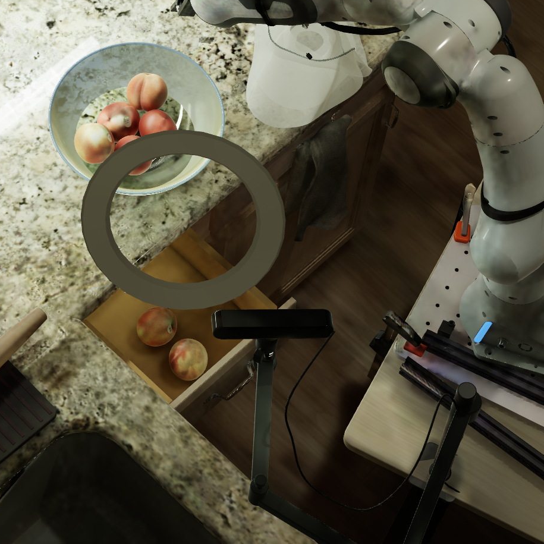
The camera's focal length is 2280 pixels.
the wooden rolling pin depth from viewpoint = 12 feet
